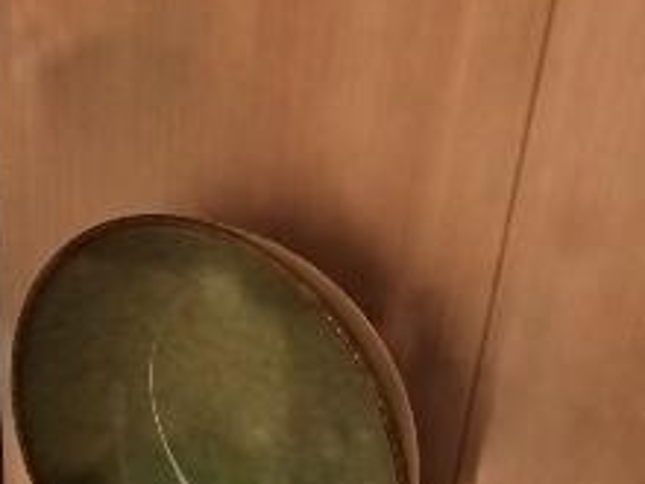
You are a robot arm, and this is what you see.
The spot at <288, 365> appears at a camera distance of 30.3 centimeters.
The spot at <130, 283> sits 32.2 centimeters from the camera.
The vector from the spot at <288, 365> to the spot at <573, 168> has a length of 15.4 centimeters.
